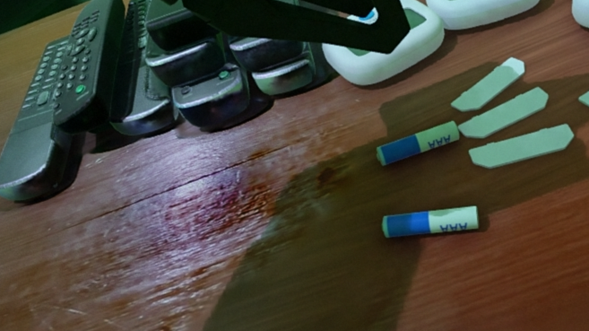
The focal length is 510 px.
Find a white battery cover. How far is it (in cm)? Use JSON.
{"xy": [532, 145], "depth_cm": 25.9}
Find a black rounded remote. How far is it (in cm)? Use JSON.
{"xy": [90, 65], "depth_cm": 35.2}
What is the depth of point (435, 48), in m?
0.325
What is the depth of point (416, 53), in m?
0.318
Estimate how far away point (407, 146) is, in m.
0.271
